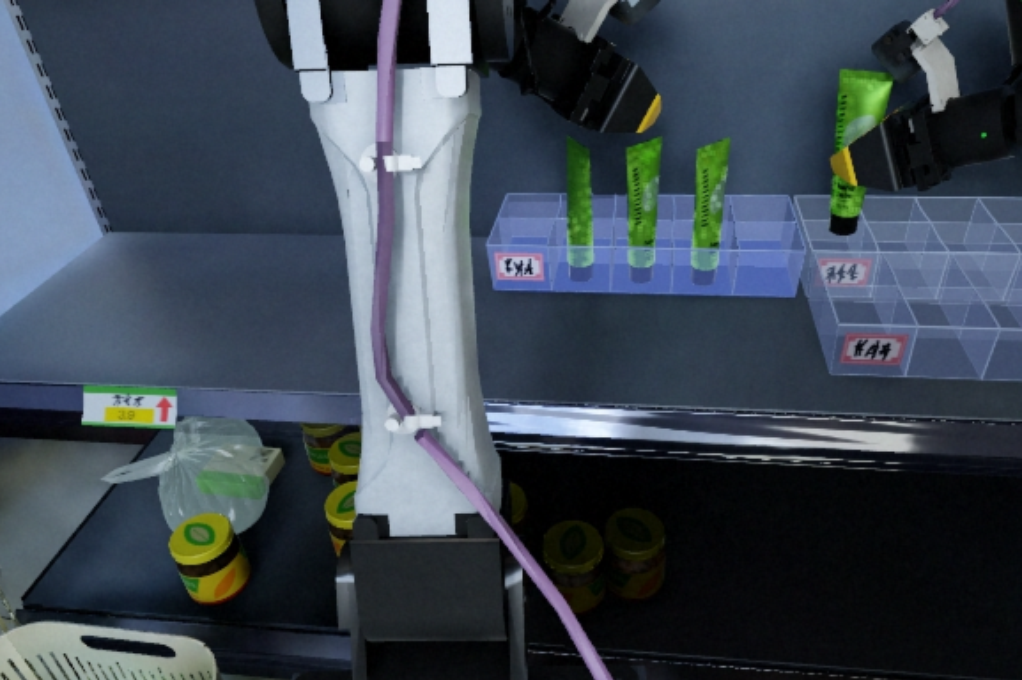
Operator: wondering how long the sauce jar at [213, 544] is
Robot: 10.0 cm
Operator: So how far away from us is the green tube at [640, 158] in this picture?
Robot: 73.2 cm
Operator: Estimate the distance between the camera and the sauce jar at [213, 544].
Robot: 80.5 cm
